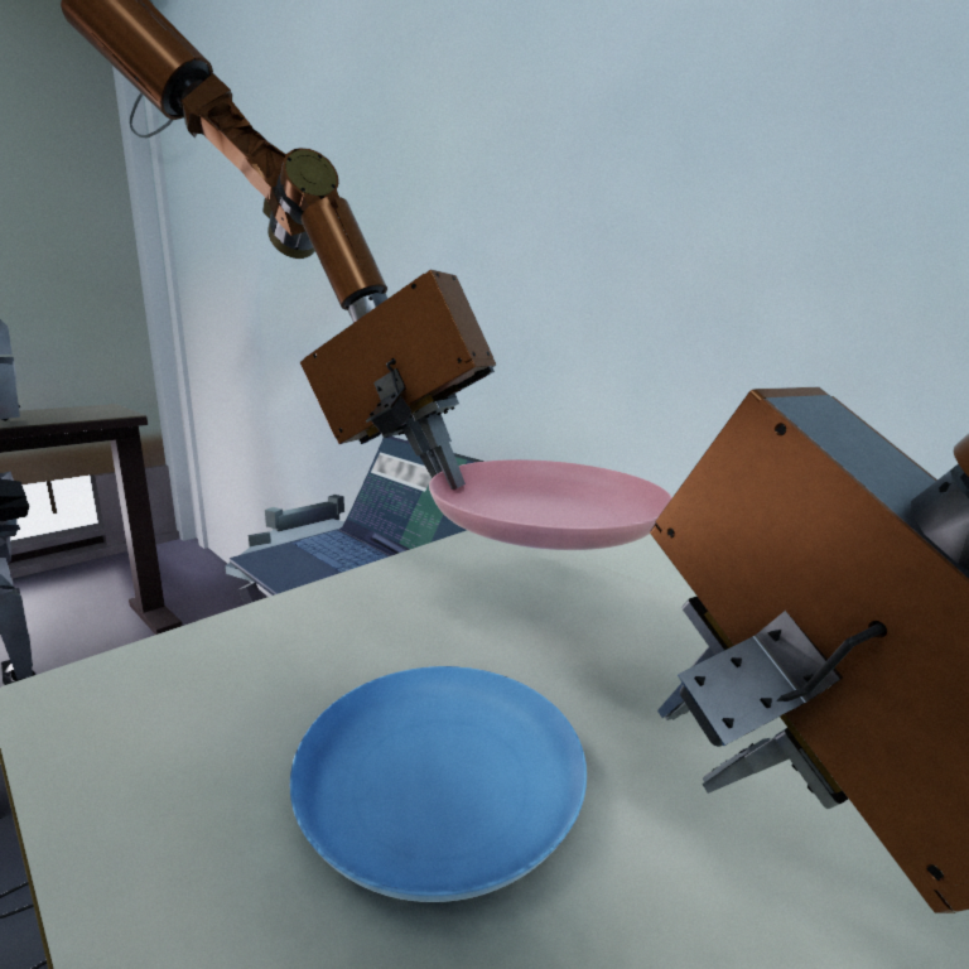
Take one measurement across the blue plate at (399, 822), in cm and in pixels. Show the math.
Physical span: about 19.0 cm
Edges: (290, 784), (586, 784)
Span in the image = 586 - 290 = 296 px
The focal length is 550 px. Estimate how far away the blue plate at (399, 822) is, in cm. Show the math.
Distance = focal length * physical span / span in the image = 550 * 19.0 / 296 = 35.3 cm
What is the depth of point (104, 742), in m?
0.408
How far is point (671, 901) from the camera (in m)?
0.309
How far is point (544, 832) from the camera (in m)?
0.338
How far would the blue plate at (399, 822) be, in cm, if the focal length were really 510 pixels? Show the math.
Distance = focal length * physical span / span in the image = 510 * 19.0 / 296 = 32.7 cm
